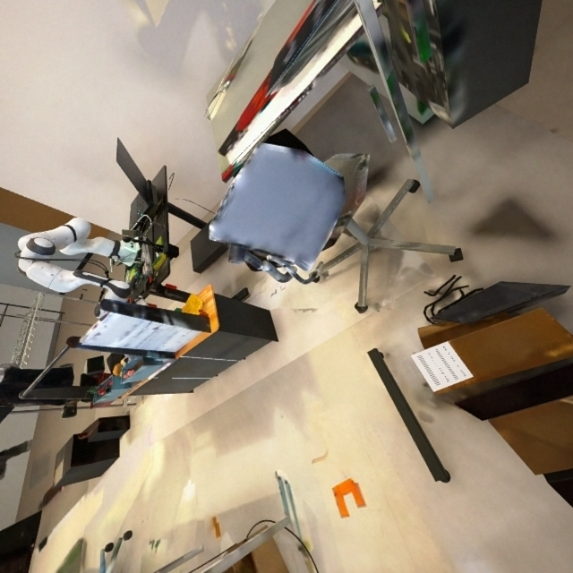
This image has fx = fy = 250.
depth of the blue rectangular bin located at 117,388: 1.54 metres
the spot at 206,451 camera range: 1.91 metres
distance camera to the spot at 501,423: 0.85 metres
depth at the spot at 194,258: 2.54 metres
